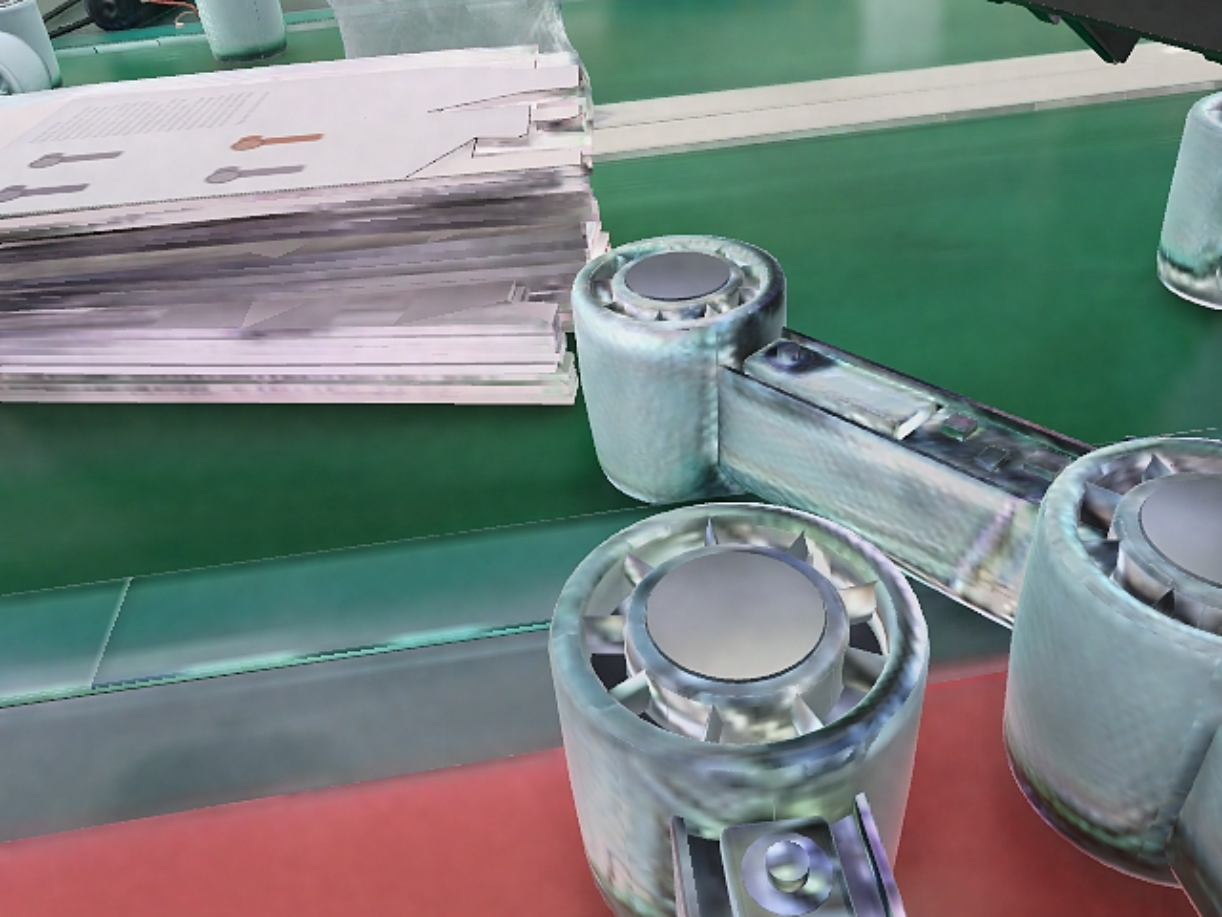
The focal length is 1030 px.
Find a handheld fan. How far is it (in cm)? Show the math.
Pixel: (732, 639)
Edges: (557, 709), (922, 709)
Size in the image = 922 - 557 = 365 px
Real size: about 5.5 cm
Distance = focal length * real size / size in the image = 1030 * 5.5 / 365 = 15.5 cm
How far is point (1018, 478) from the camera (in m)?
0.220
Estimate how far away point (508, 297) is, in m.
0.352
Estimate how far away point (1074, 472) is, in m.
0.186
